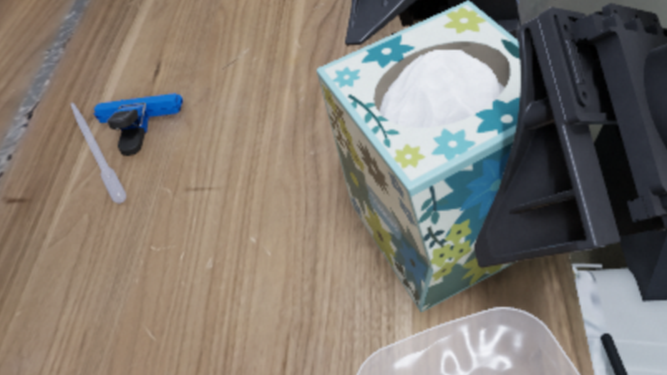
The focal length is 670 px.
The camera depth at the clear plastic pipette at x=120, y=196 is 0.526 m.
Measured from the camera, the spot at x=326, y=148 is 0.541 m away.
The 3D distance between the spot at x=664, y=150 and the clear plastic pipette at x=120, y=196 comes to 0.396 m.
The camera sees the spot at x=664, y=150 at a depth of 0.274 m.
The camera's distance to the spot at x=289, y=103 comes out to 0.585 m.
The range from the camera to the spot at x=601, y=43 is 0.278 m.
